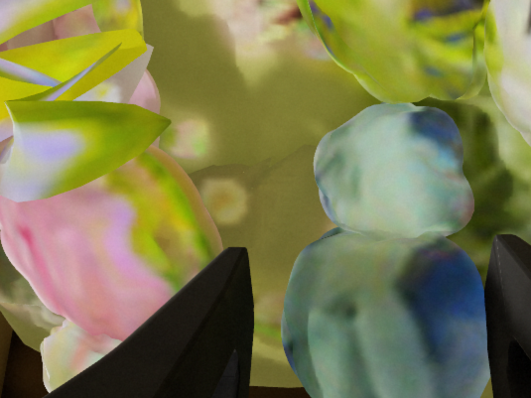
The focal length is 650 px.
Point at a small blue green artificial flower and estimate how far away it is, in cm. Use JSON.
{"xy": [404, 331], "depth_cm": 9.0}
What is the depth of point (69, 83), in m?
0.072
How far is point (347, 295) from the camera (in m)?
0.095
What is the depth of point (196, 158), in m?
0.133
